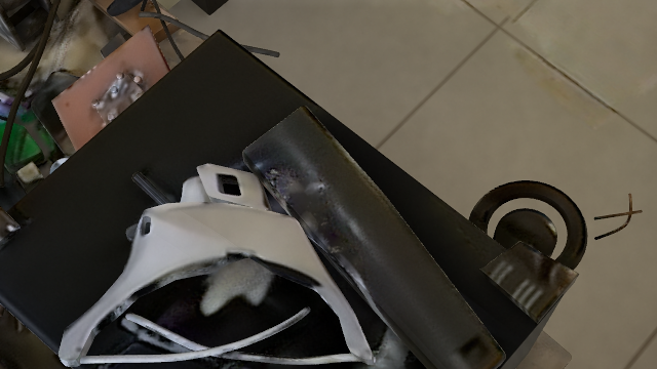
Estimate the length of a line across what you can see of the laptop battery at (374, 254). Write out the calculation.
True span ~ 4.4 cm
Edges: (346, 279), (408, 226)
Span in pixels = sqrt((408 - 346)**2 + (279 - 226)**2) = 82 px
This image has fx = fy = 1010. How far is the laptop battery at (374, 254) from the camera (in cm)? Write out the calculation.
Distance = focal length * true span / span in pixels = 1010 * 4.4 / 82 = 54.2 cm
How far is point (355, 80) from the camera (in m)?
1.564
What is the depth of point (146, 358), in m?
0.487
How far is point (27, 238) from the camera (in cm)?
54.7
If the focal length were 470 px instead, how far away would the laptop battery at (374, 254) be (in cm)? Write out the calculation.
Distance = focal length * true span / span in pixels = 470 * 4.4 / 82 = 25.2 cm
